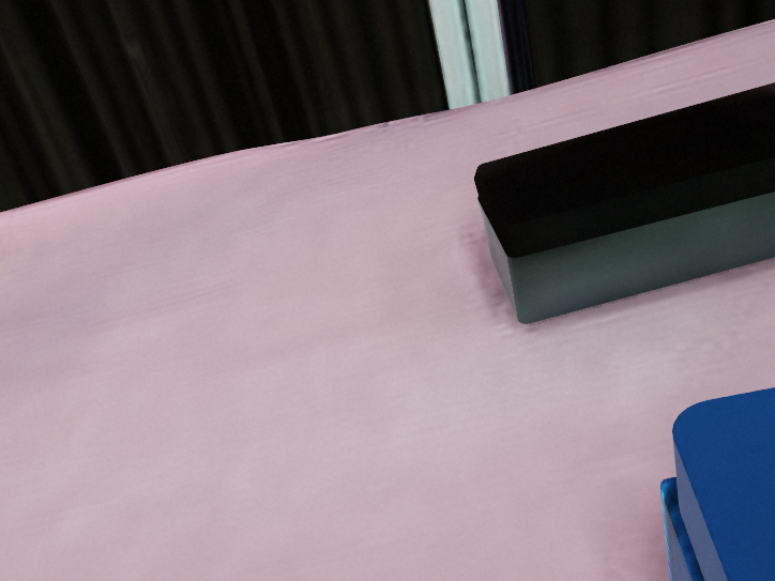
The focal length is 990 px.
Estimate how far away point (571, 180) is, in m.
0.311
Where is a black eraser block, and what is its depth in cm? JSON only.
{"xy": [647, 176], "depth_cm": 30.5}
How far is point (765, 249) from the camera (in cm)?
31.7
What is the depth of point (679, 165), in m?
0.304
